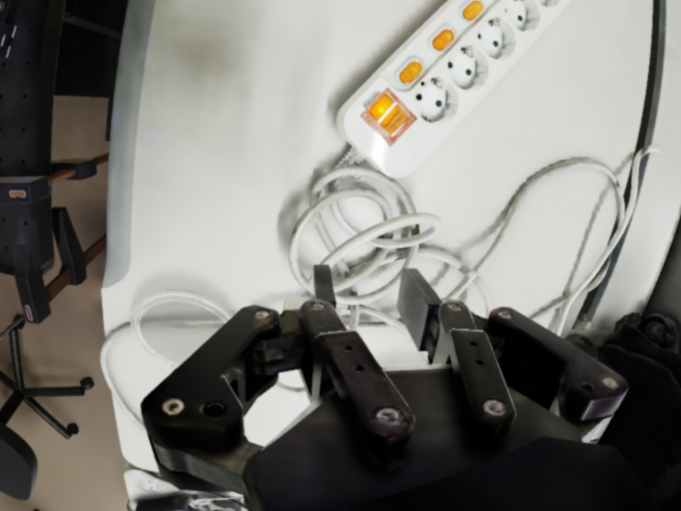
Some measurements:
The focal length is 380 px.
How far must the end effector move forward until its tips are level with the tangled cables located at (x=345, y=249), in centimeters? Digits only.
9.5

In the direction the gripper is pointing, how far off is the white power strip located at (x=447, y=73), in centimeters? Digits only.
14.4

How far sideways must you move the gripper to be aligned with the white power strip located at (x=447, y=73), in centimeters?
right by 9.1

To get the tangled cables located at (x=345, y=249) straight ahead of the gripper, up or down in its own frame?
down

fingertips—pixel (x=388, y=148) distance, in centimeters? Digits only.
15.8

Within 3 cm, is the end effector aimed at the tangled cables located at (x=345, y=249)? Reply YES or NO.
YES

